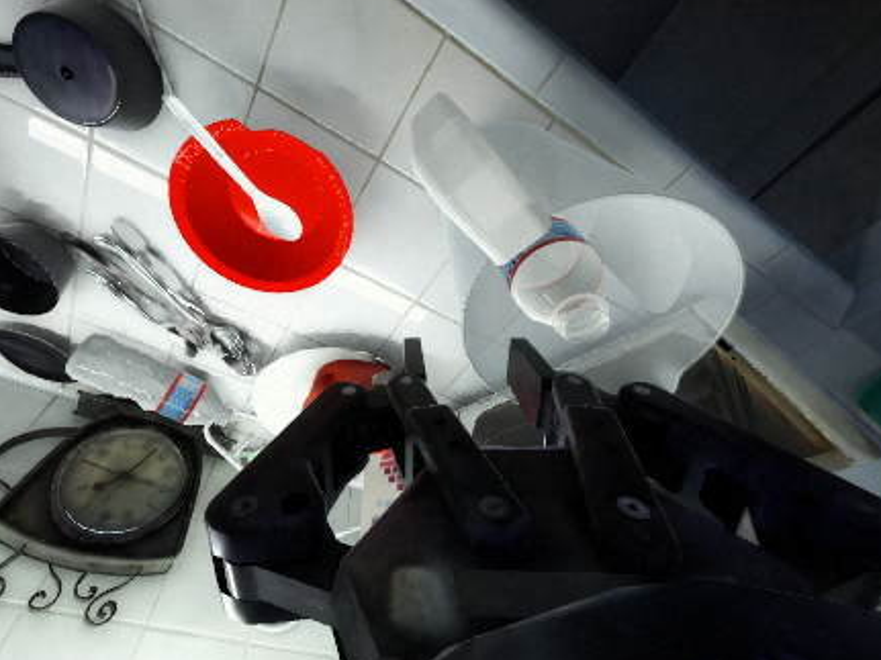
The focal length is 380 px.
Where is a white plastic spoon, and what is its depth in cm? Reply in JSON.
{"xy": [274, 221], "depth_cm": 36.1}
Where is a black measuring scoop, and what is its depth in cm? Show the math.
Position in the image: (117, 82)
Edge pixels: (44, 104), (96, 0)
Size in pixels = √((96 - 44)² + (104 - 0)²) = 116 px
Real size ≈ 8.2 cm
Depth = focal length × real size / size in pixels = 380 × 8.2 / 116 = 26.9 cm
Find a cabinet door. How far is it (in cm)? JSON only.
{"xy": [824, 13], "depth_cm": 57.3}
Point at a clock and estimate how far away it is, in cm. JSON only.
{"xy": [105, 487], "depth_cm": 42.1}
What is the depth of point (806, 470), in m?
0.083
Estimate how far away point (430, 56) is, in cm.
29.1
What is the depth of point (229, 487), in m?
0.081
